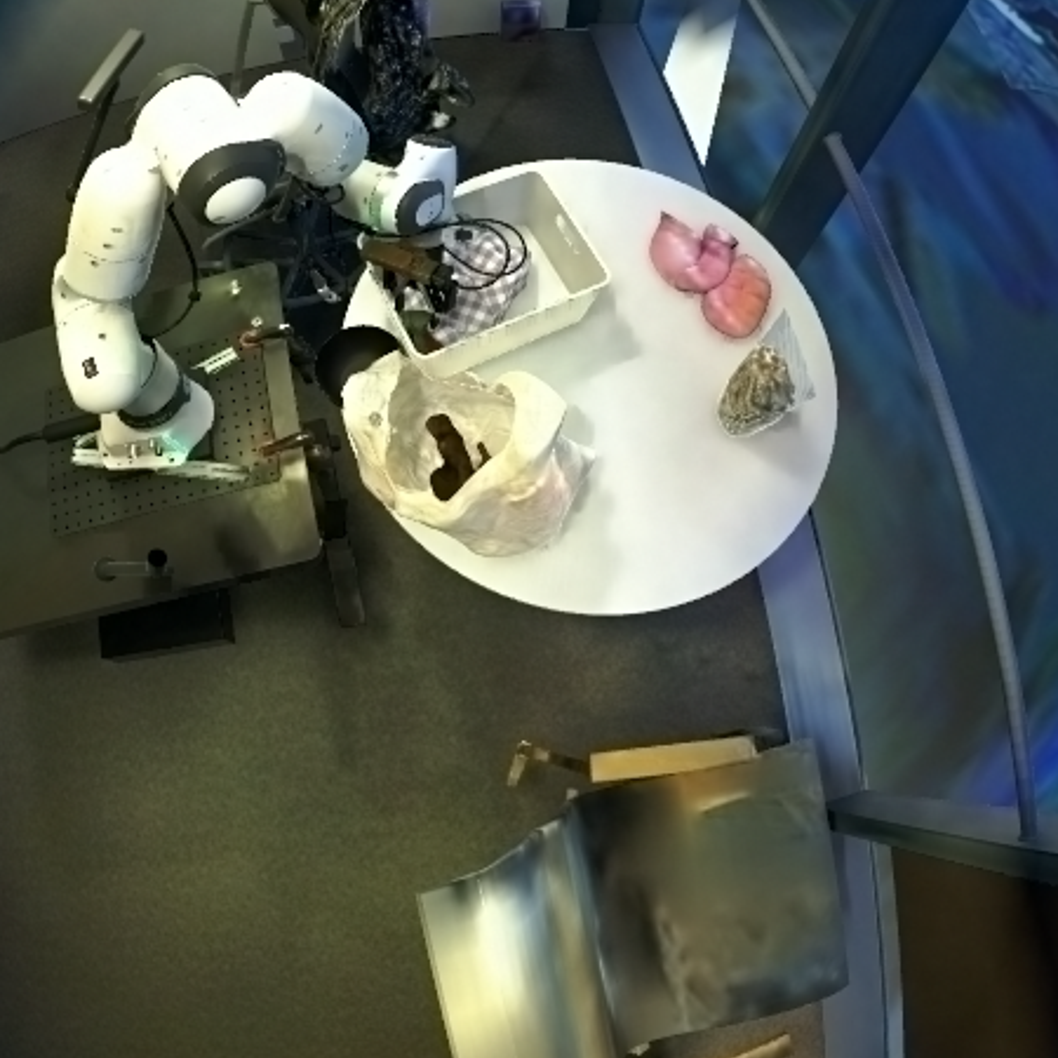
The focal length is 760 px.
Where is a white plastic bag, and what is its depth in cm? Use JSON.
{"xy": [534, 471], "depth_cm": 108.4}
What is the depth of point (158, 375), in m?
1.020
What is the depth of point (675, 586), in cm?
131.1
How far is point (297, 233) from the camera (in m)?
1.915
